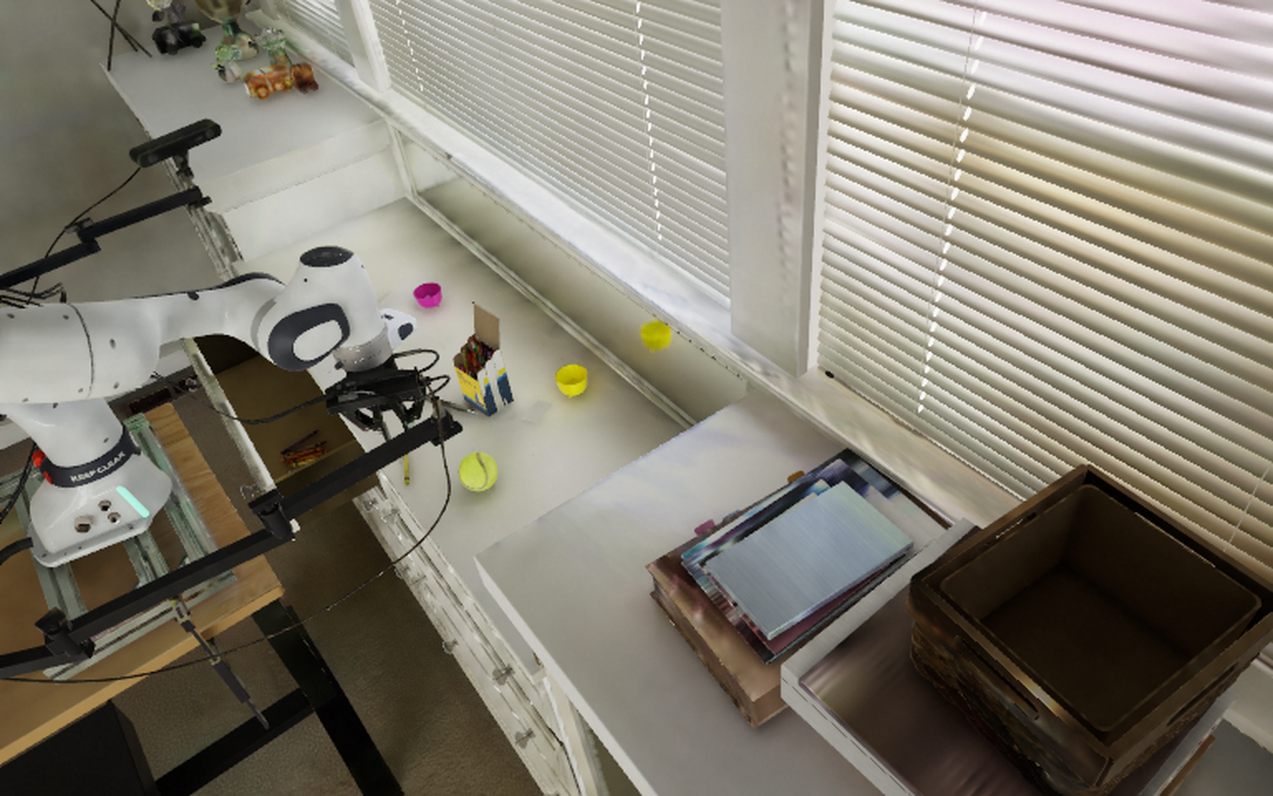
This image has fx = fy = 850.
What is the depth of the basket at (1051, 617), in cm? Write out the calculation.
Actual span ≈ 22.7 cm
Opposite edges: (973, 727), (1180, 524)
Span in pixels = √((1180 − 973)² + (727 − 524)²) = 290 px
Depth = focal length × actual span / span in pixels = 850 × 22.7 / 290 = 66.5 cm
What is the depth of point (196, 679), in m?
2.19
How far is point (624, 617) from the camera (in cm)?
93.2
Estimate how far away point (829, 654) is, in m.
0.74
